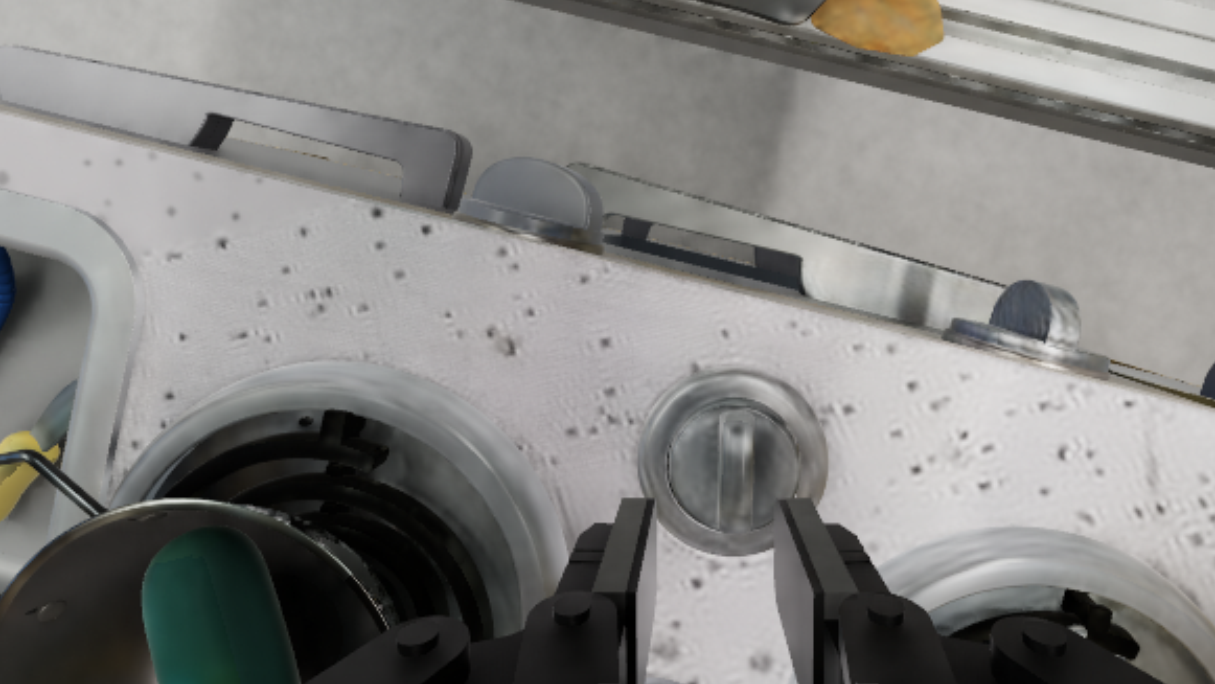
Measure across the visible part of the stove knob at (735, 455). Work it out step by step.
True size ≈ 3.5 cm
Endpoints: (735, 397), (735, 534)
Size in pixels = 534 − 397 = 137 px
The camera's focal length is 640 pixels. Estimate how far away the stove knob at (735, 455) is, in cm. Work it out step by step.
Distance from the camera = focal length × true size ÷ size in pixels = 640 × 3.5 ÷ 137 = 16.4 cm
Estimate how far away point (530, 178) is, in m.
0.240
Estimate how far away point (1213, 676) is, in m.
0.173
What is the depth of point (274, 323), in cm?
18.6
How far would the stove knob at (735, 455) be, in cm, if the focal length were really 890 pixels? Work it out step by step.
Distance from the camera = focal length × true size ÷ size in pixels = 890 × 3.5 ÷ 137 = 22.7 cm
